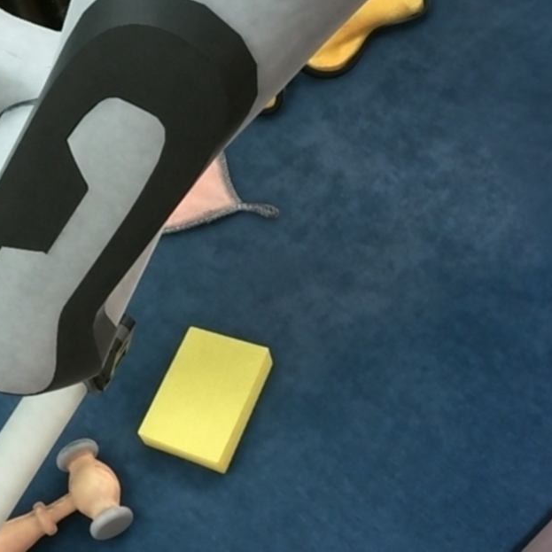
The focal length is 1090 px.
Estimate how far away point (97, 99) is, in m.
0.345
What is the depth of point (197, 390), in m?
0.824
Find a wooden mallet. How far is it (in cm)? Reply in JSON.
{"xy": [97, 482], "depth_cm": 78.8}
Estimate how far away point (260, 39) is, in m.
0.328
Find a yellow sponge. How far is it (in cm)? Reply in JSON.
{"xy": [213, 363], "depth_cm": 83.4}
